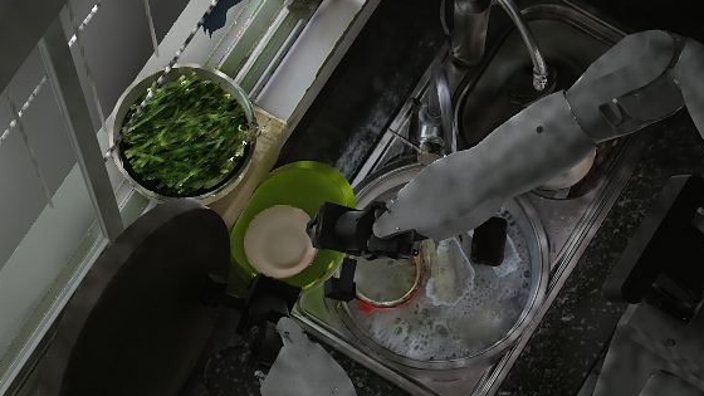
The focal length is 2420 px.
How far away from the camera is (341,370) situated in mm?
3409

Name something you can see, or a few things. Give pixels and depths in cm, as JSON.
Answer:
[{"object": "dark brown sponge", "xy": [493, 250], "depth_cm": 381.7}, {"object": "large steel basin", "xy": [460, 336], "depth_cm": 378.9}, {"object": "blue rag", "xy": [219, 11], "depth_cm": 347.5}]

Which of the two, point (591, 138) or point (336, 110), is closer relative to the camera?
point (591, 138)

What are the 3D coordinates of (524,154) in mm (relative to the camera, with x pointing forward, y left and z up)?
(3363, -240, 61)

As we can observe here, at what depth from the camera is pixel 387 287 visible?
381.3 centimetres

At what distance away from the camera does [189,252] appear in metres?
3.521

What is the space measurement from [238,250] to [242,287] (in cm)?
6.2

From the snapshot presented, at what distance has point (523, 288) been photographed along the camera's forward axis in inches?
150.15

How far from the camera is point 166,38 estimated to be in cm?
376.1

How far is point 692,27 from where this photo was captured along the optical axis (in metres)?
3.911

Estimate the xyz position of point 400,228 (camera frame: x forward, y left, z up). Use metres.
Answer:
(3.417, -0.068, -0.043)

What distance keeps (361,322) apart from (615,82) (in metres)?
0.686

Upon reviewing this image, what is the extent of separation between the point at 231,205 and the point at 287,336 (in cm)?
32.1

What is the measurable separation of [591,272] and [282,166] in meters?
0.510

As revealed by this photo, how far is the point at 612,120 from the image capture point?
3.361 metres

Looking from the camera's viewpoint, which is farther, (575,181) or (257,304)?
(575,181)

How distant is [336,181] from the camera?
12.181 ft

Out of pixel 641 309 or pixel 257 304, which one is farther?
pixel 257 304
